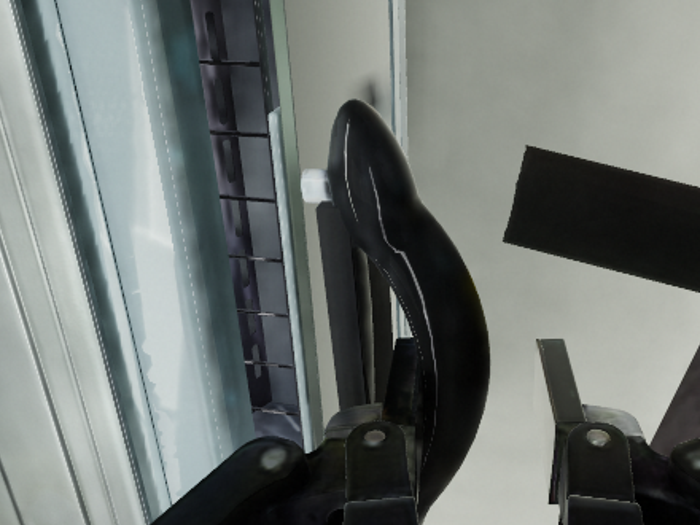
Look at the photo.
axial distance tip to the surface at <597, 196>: 160 millimeters
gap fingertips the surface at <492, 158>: 171 millimeters
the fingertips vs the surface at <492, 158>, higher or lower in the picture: Lower
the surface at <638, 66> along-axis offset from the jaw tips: 158 millimeters
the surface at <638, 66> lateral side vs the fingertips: Right
